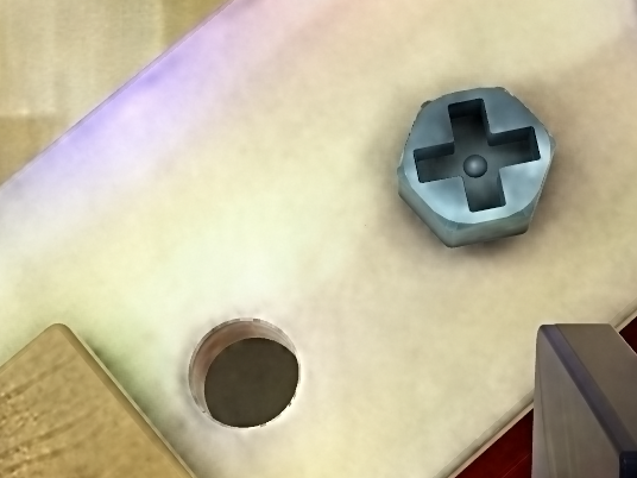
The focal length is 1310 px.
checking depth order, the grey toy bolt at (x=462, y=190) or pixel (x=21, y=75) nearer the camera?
The grey toy bolt at (x=462, y=190).

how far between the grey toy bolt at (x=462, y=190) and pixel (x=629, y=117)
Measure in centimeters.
2.8 centimeters.

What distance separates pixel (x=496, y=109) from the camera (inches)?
6.6 inches.

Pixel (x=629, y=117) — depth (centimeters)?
17.6 centimeters.

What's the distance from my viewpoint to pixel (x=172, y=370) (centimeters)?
17.1 centimeters.

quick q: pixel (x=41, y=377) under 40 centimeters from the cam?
Yes.

